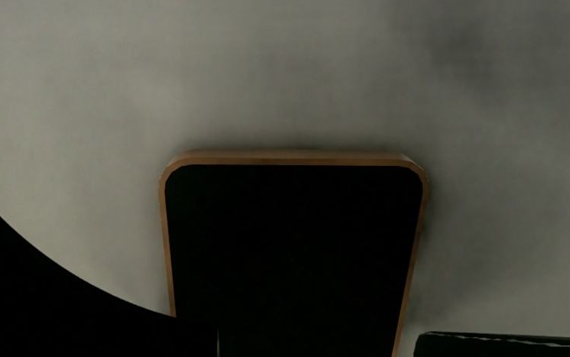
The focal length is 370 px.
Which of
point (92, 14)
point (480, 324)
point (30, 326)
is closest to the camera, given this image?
point (30, 326)

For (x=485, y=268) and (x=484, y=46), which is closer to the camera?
(x=484, y=46)

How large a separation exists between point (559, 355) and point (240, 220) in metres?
0.074

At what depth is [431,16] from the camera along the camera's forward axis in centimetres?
9.8

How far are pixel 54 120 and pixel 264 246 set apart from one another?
0.229 feet

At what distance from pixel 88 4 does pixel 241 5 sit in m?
0.038

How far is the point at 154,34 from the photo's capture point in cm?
9.4

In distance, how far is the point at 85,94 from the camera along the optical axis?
9.8cm

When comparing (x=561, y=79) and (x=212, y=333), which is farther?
(x=561, y=79)

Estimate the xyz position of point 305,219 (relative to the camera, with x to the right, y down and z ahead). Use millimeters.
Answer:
(6, 12, 106)

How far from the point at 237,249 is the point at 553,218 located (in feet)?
0.331

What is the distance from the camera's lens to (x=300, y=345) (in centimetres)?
12.3

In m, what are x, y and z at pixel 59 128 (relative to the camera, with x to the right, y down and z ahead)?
(-0.064, -0.014, 0.100)

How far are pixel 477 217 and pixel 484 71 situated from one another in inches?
1.78

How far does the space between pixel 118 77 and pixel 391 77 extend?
0.074 meters

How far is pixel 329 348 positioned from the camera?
124mm

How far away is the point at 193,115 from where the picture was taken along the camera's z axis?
4.01 inches

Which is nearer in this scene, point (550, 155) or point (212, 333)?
point (212, 333)

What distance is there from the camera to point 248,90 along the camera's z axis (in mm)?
101

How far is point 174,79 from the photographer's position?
0.322 feet

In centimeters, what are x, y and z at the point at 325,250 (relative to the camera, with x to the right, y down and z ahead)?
(1.2, 2.1, 11.0)

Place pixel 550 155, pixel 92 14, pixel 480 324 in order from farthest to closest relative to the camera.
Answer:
pixel 480 324 > pixel 550 155 > pixel 92 14

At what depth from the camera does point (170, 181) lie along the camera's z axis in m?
0.099
